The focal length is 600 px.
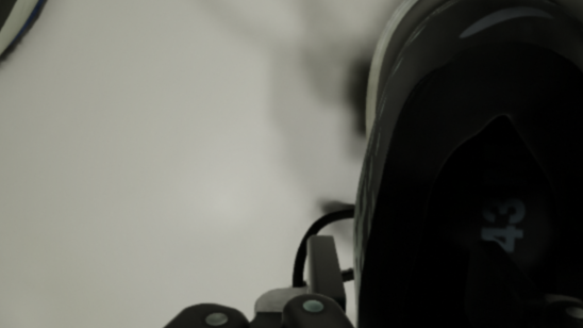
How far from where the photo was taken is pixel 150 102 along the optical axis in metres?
0.270

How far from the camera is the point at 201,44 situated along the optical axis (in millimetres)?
257

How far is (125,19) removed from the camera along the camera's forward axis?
0.863 ft

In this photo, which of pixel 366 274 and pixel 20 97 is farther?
pixel 20 97

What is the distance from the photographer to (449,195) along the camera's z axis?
8.38 inches

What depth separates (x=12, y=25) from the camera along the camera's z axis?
259 mm

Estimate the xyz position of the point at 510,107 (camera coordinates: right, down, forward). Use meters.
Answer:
(0.046, -0.012, 0.126)

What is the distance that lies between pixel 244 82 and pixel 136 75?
50 mm

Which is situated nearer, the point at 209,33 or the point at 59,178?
the point at 209,33

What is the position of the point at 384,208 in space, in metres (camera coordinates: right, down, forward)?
(0.025, 0.012, 0.160)

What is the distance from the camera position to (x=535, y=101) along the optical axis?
4.95 inches

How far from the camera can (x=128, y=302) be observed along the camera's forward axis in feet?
0.982

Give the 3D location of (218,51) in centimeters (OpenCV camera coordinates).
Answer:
(-3.1, -4.7, 25.6)

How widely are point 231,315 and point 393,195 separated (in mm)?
61

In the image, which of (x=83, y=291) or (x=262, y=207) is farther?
(x=83, y=291)

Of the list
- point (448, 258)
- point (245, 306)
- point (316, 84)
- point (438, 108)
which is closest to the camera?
point (438, 108)

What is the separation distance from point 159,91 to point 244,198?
0.061 metres

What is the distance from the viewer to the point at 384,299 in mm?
166

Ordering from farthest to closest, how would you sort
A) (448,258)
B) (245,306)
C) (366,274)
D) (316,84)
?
(245,306) > (316,84) > (448,258) > (366,274)

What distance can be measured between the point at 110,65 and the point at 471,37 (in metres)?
0.178

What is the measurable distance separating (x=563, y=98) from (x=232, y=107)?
0.157 m

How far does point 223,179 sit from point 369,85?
0.266 feet

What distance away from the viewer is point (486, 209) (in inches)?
8.30
